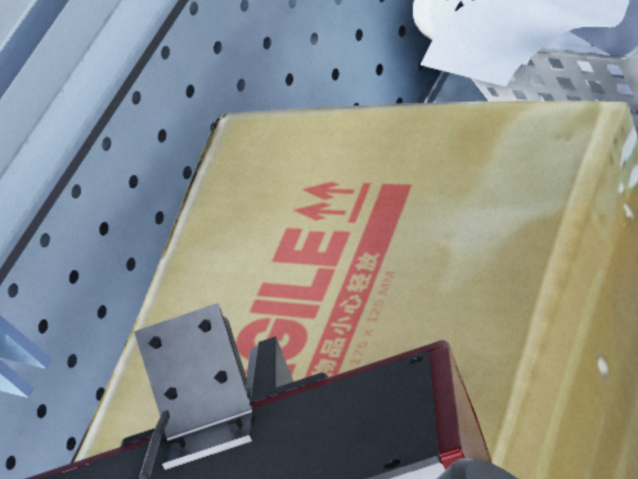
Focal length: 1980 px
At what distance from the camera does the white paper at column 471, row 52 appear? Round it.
About 87 cm.
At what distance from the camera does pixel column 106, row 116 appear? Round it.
About 36 cm.
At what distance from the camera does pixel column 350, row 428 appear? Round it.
About 55 cm.
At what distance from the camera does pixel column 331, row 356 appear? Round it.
About 72 cm.
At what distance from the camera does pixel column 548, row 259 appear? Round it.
About 71 cm.
